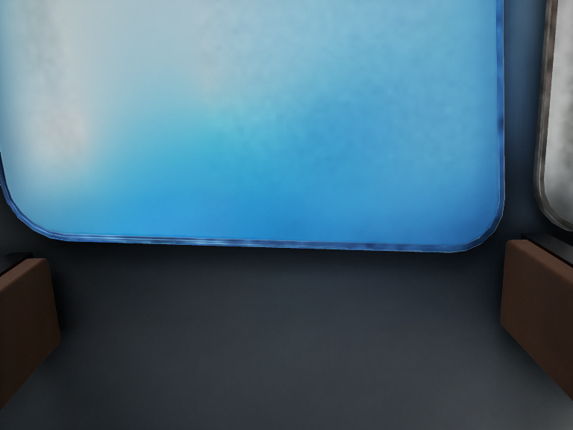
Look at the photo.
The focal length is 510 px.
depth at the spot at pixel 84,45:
7.4 centimeters
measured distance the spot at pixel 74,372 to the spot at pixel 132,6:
6.2 centimeters
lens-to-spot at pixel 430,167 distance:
7.8 centimeters
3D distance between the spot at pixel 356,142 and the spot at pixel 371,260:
2.1 centimeters
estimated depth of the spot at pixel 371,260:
8.6 centimeters
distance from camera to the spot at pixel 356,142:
7.7 centimeters
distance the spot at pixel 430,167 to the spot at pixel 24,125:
6.2 centimeters
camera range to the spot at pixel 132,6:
7.3 centimeters
